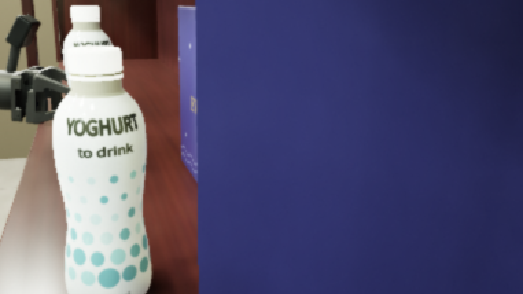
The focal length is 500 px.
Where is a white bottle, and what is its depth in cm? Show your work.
Location: (91, 128)
Endpoints: (63, 196), (142, 193)
Span in the image = √((142 - 63)² + (196 - 193)²) = 79 px
Actual span ≈ 5.9 cm
Distance from the camera = focal length · actual span / span in the image = 500 · 5.9 / 79 = 37.3 cm
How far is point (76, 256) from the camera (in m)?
0.39
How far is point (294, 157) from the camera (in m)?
0.25
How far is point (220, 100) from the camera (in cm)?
27.2
